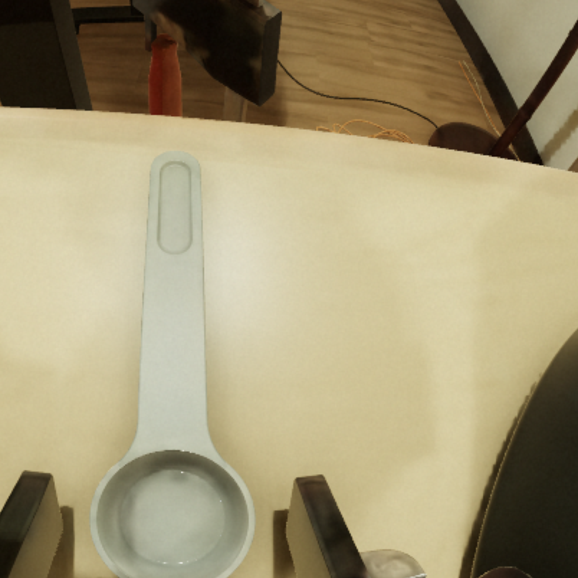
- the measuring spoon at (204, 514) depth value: 0.113 meters
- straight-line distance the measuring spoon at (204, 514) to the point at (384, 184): 0.137 meters
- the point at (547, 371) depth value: 0.143 meters
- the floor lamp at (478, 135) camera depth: 1.304 meters
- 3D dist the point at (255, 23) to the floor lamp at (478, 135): 1.341 meters
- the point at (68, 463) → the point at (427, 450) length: 0.113 meters
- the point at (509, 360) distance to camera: 0.156 meters
